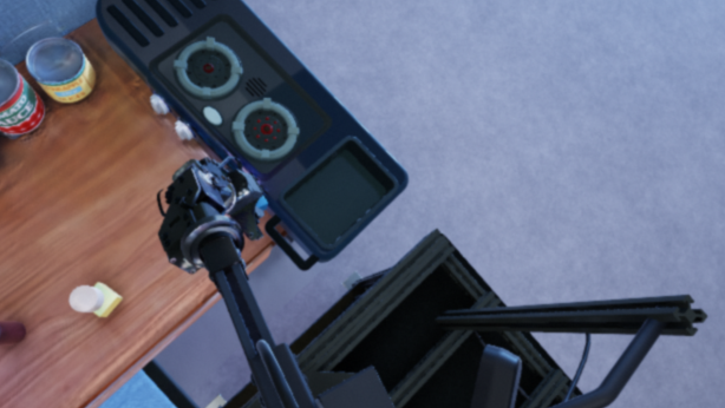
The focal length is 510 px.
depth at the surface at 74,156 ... 653 mm
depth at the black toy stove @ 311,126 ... 695 mm
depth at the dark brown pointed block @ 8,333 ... 551 mm
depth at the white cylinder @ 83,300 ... 563 mm
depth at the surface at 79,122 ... 664 mm
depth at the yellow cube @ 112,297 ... 598 mm
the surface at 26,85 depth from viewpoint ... 604 mm
